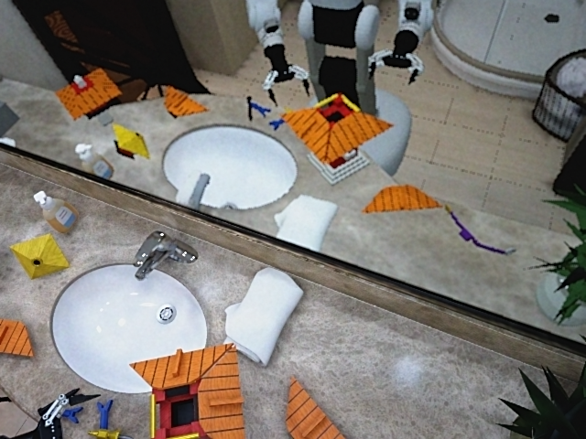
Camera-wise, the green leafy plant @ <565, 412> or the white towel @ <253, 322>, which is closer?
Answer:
The green leafy plant
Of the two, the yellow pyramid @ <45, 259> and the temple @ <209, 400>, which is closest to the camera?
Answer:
The temple
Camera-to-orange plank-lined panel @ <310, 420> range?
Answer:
94 cm
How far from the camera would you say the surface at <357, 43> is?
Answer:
46 cm
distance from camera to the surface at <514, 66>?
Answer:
41 cm
